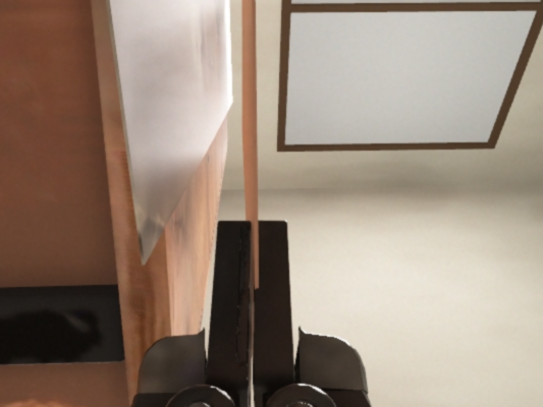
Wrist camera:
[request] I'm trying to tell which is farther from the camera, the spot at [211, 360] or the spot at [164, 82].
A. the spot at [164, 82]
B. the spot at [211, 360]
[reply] A
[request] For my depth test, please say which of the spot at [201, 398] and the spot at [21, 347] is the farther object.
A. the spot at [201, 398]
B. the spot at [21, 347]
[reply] B
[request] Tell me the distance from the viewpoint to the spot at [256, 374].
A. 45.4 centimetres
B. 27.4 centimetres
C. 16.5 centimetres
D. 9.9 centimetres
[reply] D
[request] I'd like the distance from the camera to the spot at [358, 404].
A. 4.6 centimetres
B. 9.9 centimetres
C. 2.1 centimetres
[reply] B
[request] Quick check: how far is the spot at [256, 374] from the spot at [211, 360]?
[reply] 0.8 centimetres
